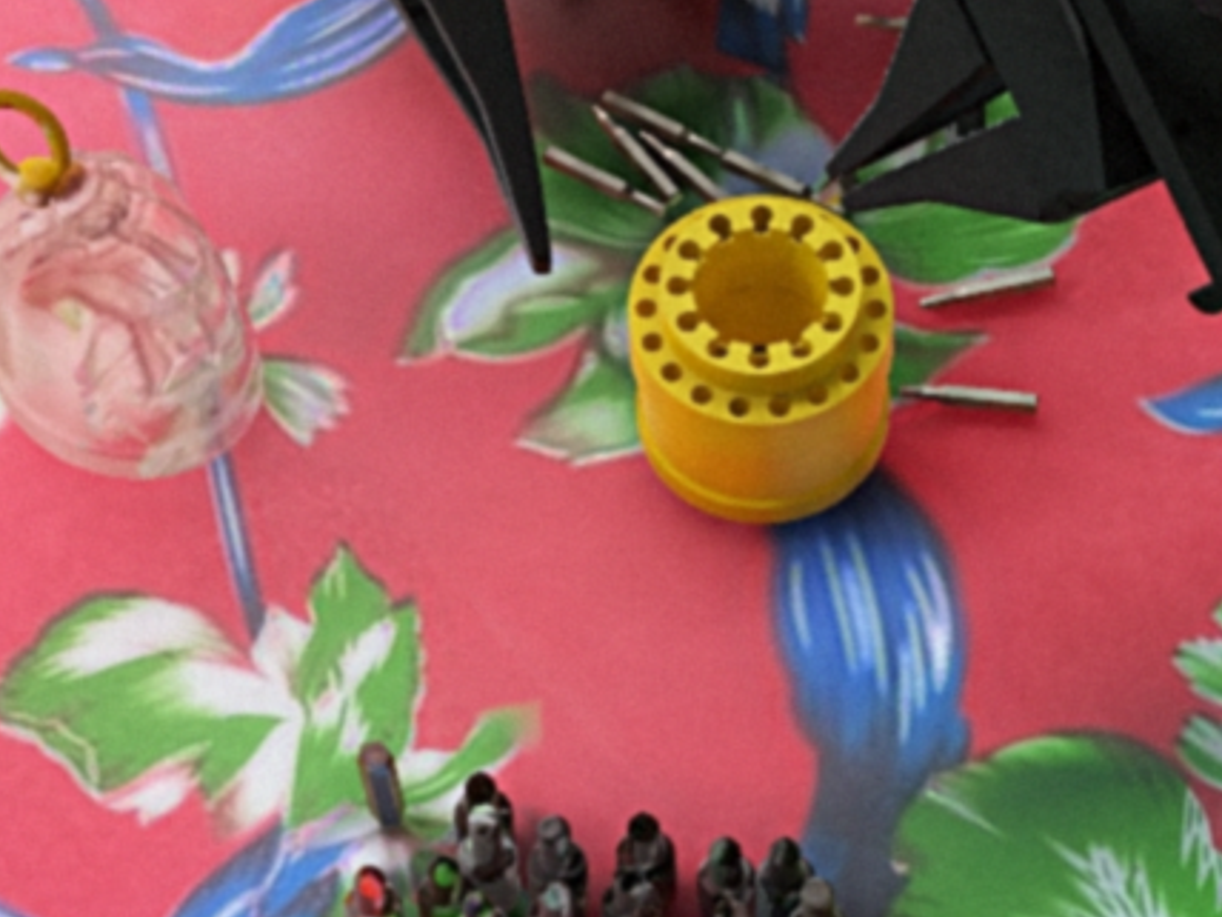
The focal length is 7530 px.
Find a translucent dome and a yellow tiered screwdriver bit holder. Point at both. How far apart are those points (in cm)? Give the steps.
Translucent dome: pixel (84, 321), depth ≈ 142.4 cm
Yellow tiered screwdriver bit holder: pixel (789, 435), depth ≈ 142.4 cm
Offset in the image plane ≈ 13.5 cm
Depth offset = 142.4 - 142.4 = 0.0 cm
Straight-line distance = sqrt(offset in the image plane^2 + depth offset^2) = sqrt(13.5^2 + 0.0^2) = 13.5 cm
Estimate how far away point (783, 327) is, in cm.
146.2
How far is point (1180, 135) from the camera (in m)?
1.28
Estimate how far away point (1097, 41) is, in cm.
128.2
